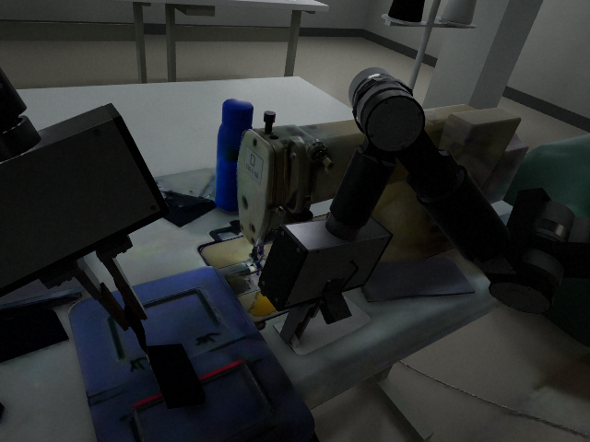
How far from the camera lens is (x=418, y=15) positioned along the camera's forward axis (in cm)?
84.6

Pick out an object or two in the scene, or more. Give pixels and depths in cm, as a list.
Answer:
- black cloth scraps (183, 216): 72.2 cm
- black cloth scrap (194, 202): 75.8 cm

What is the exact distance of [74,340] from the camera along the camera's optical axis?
495 mm

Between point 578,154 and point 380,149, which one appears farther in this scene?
point 578,154

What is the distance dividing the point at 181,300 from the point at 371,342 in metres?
0.266

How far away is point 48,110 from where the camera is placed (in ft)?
3.254

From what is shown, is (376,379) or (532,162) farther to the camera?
(532,162)

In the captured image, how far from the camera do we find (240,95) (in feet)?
4.130

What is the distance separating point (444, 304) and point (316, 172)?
0.984ft

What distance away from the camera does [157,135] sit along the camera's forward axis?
963mm

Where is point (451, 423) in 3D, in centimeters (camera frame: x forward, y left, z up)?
(127.8, -48.1, -62.3)

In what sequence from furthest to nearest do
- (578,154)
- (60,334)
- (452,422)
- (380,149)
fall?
(578,154) → (452,422) → (60,334) → (380,149)

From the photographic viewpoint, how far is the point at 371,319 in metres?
0.594

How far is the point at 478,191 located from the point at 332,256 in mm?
183

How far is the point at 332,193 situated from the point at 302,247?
0.180 m

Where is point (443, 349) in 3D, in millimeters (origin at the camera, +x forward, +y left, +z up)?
(1511, -542, -468)

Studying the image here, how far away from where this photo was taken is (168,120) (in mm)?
1041

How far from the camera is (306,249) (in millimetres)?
399
